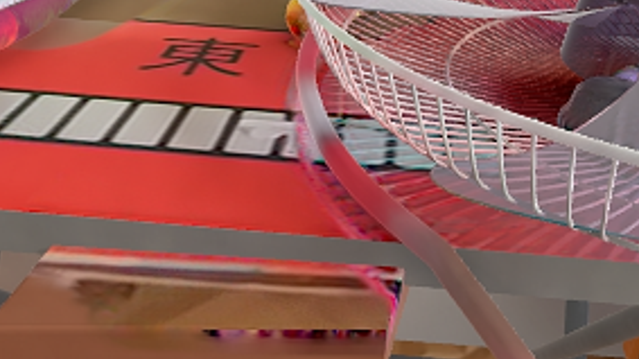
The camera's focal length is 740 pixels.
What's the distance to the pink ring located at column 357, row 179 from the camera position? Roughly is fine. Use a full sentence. The camera sees the pink ring located at column 357, row 179 at a depth of 0.27 meters.
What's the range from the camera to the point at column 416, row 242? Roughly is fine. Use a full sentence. Along the camera's viewing axis, the point at column 416, row 242 is 0.24 meters out.
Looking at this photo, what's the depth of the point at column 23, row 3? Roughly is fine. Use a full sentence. Measured from the camera, the point at column 23, row 3 is 0.41 meters away.
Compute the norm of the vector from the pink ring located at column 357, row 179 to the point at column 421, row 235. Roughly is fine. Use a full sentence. The point at column 421, row 235 lies at a distance from the pink ring located at column 357, row 179 of about 0.04 meters.
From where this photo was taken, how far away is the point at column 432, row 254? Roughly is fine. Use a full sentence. The distance between the camera and the point at column 432, row 254 comes out to 0.23 meters.
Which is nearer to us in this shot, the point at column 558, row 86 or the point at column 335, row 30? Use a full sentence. The point at column 558, row 86 and the point at column 335, row 30 differ in depth, and the closer of them is the point at column 335, row 30.
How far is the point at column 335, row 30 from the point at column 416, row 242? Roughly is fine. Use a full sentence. The vector from the point at column 335, row 30 to the point at column 416, row 242 has a length of 0.07 meters.
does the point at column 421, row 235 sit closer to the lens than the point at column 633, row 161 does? Nope
